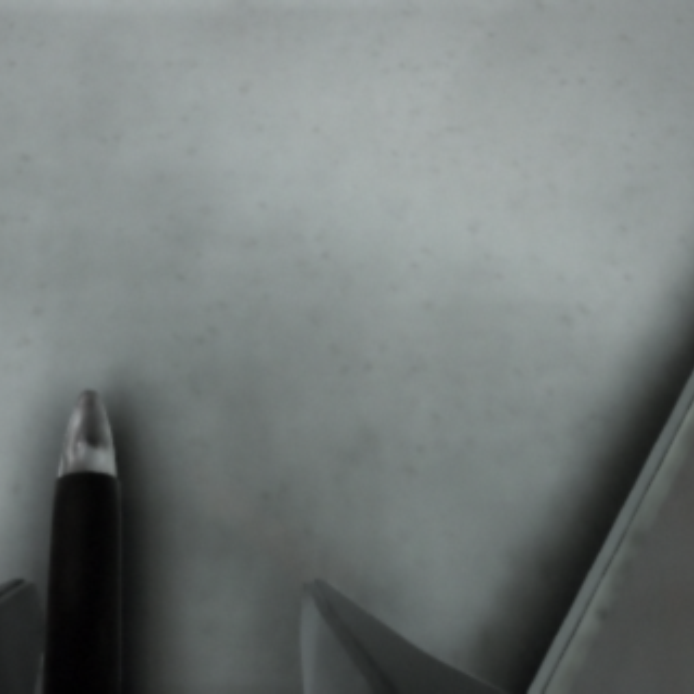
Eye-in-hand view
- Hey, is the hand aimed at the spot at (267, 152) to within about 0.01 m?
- No
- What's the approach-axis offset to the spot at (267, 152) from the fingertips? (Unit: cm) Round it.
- 10 cm
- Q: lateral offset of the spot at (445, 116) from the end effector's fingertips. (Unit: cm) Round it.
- 6 cm to the right
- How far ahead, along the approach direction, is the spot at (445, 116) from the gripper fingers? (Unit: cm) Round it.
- 11 cm
